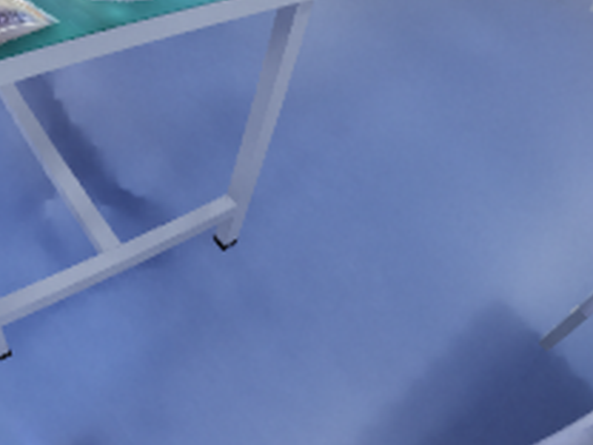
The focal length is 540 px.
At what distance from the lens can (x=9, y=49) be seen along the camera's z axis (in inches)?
19.70

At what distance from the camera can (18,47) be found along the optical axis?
50.7 cm

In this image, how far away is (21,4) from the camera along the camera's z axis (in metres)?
0.53

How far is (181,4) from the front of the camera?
2.094ft

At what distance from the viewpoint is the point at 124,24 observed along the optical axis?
1.910 ft

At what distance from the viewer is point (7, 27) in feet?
1.61
